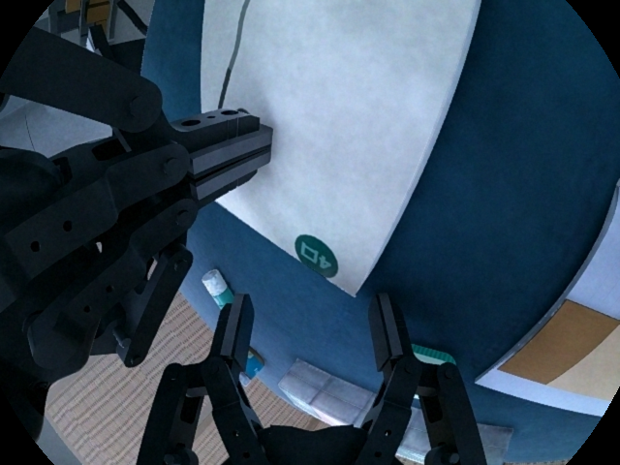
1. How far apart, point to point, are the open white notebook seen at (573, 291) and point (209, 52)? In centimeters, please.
Estimated: 18.7 cm.
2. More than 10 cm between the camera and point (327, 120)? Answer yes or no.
no
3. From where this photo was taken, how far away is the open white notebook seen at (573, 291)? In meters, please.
I'd say 0.051 m.
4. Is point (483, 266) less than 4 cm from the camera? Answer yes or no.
no
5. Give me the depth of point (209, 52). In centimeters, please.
It's about 8.0 cm away.
